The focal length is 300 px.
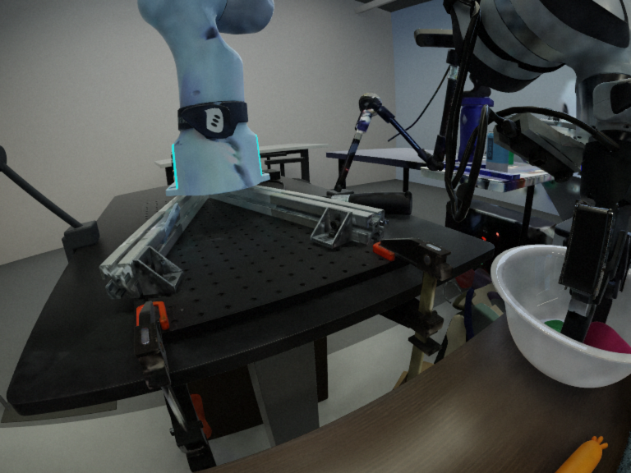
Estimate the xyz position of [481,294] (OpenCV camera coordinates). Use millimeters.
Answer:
(500, 174, 801)

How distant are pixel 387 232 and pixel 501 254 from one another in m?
0.207

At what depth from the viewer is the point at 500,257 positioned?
26.3 centimetres

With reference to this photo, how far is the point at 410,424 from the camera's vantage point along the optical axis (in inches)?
6.98

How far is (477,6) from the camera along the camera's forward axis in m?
0.178

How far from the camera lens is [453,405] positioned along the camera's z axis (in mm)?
188

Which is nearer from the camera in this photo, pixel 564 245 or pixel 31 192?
pixel 31 192

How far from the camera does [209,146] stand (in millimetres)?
422

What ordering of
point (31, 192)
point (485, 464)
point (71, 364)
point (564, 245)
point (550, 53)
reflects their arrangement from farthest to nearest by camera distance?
point (564, 245)
point (31, 192)
point (71, 364)
point (550, 53)
point (485, 464)

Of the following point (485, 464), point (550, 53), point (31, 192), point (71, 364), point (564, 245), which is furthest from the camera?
point (564, 245)

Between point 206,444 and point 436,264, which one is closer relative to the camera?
point 206,444

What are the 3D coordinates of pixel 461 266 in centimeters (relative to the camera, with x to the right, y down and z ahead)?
(18.0, 3.7, 34.2)

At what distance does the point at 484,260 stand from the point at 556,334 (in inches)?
9.44

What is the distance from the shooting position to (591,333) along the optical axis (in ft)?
0.534

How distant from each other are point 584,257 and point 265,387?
0.361 metres

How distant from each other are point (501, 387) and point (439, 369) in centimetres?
5.7

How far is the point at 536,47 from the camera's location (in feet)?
0.520

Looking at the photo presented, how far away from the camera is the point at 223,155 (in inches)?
17.03

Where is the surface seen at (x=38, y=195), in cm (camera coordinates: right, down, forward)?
(-47.7, -7.0, 36.0)

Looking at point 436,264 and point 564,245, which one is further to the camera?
point 564,245

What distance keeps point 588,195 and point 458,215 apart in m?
0.133

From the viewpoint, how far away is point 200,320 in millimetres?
237

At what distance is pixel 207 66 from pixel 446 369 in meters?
0.483
